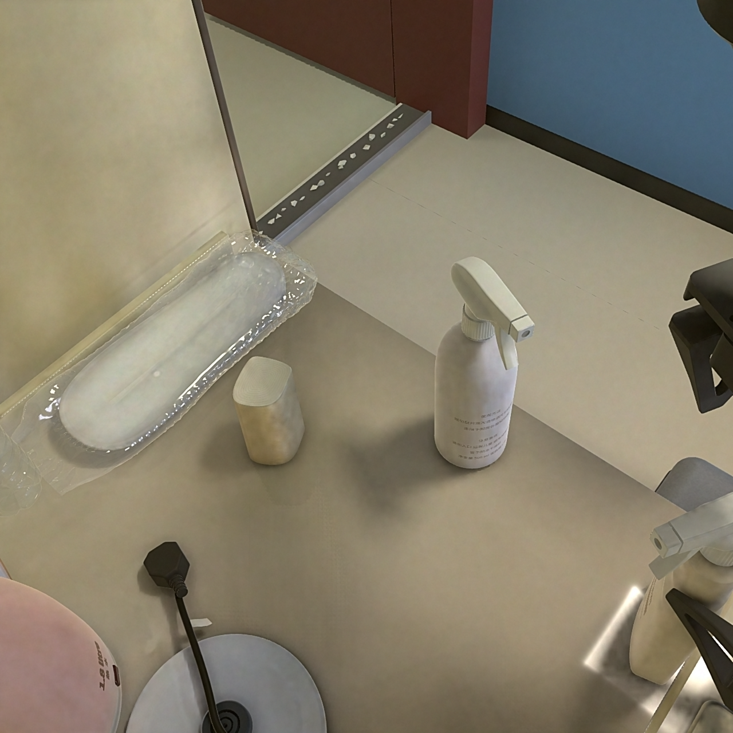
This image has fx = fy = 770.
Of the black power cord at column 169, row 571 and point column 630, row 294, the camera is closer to the black power cord at column 169, row 571.
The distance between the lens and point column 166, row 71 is 27.8 inches.
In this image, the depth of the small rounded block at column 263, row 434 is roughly 27.7 inches.
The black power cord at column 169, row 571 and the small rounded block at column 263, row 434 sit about 5.6 inches from each other.
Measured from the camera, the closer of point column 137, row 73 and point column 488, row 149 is point column 137, row 73.
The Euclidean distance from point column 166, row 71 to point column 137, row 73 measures 1.3 inches.
